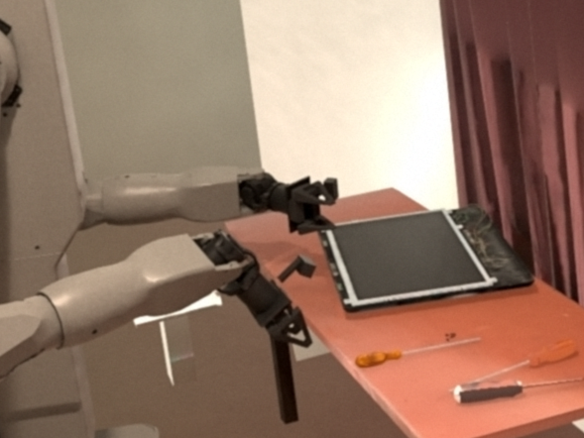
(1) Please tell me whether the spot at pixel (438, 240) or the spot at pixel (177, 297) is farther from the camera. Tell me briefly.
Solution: The spot at pixel (438, 240), by depth.
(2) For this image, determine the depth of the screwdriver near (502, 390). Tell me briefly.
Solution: Maybe 224 cm.
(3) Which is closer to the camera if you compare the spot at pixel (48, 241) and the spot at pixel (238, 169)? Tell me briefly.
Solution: The spot at pixel (48, 241).
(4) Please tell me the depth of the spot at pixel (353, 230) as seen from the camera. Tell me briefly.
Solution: Around 301 cm.
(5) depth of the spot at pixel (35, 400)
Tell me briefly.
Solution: About 253 cm.
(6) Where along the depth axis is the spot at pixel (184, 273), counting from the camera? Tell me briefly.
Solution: Roughly 222 cm.
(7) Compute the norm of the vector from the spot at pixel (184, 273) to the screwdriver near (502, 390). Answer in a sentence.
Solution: The distance is about 54 cm.
